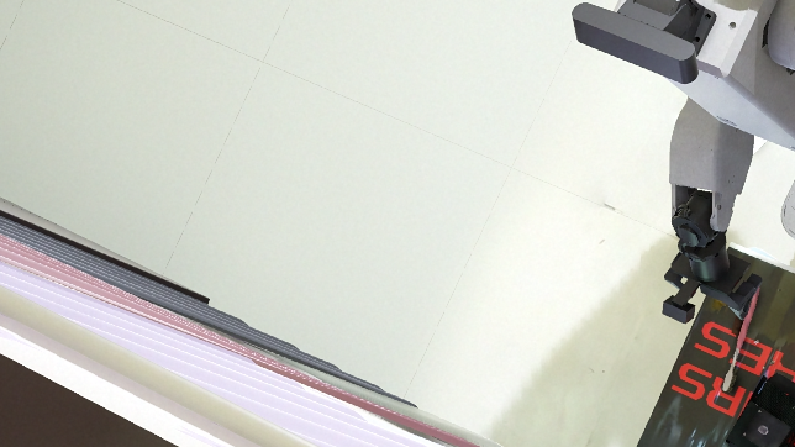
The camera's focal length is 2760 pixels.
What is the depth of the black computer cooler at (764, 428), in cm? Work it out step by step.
Physical size ≈ 9.9 cm
Endpoints: (740, 415), (793, 445)
Size in pixels = √((793 - 740)² + (445 - 415)²) = 61 px
Distance from the camera = focal length × physical size / size in pixels = 2760 × 9.9 / 61 = 447.9 cm
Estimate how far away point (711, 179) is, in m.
3.98
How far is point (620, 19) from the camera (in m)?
3.38
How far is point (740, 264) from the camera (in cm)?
412.9
